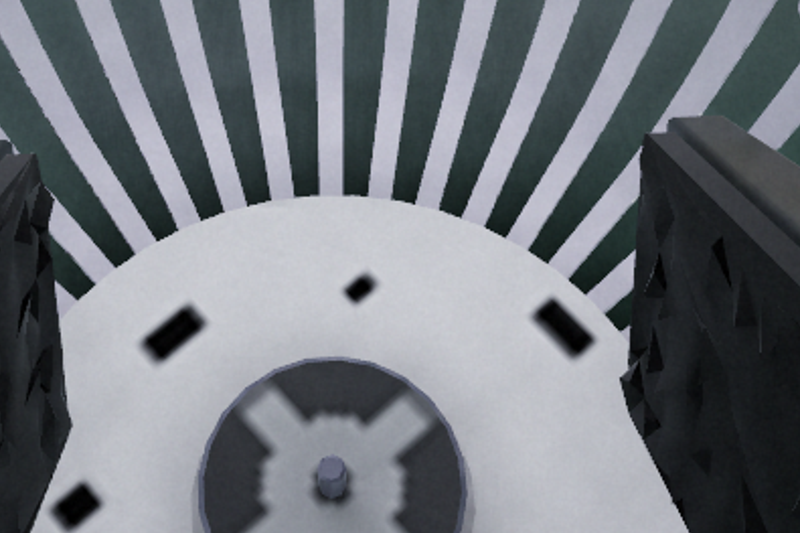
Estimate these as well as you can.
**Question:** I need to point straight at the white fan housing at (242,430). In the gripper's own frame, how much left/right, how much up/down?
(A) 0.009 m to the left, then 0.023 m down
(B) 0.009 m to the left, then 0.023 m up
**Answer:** (A)

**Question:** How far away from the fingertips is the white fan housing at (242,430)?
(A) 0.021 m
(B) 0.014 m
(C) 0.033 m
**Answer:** (C)

